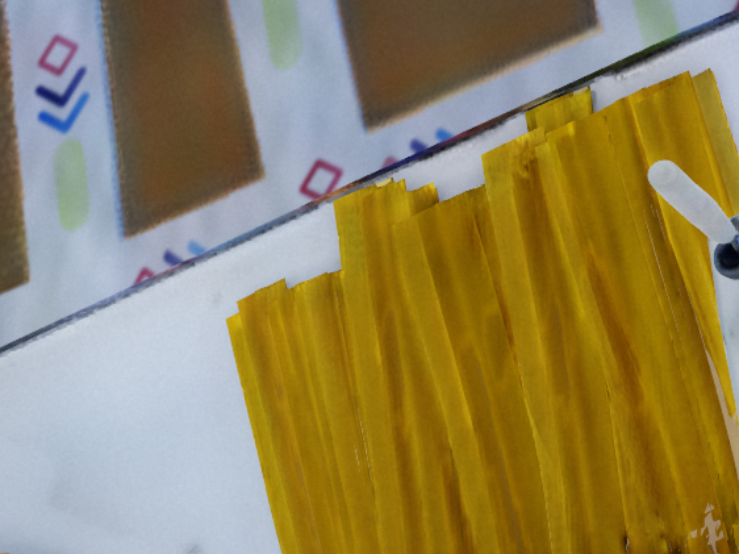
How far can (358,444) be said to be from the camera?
187.3cm

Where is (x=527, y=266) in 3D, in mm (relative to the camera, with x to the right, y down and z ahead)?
(64, -4, 1848)

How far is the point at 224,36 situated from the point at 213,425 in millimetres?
176

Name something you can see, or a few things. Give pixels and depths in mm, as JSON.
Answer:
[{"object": "white rounded rod", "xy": [710, 211], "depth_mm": 1425}, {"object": "fabric strips", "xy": [474, 392], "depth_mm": 1844}]

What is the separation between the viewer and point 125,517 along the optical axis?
6.368 ft

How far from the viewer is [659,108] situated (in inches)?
72.23

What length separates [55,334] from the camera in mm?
1994

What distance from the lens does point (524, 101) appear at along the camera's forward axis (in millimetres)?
1878

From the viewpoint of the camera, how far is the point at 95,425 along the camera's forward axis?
1966 mm

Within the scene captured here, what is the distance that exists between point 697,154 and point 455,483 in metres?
0.165

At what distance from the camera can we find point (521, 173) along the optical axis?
6.113ft

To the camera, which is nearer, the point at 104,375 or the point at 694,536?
the point at 694,536

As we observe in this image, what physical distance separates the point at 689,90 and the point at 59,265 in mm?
320

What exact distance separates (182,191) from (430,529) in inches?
8.73

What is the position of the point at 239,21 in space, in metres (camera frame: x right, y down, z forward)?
(-0.056, -0.111, 1.979)

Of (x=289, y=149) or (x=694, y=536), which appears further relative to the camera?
(x=289, y=149)

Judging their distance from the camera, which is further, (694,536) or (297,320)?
(297,320)

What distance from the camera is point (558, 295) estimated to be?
183.4 cm
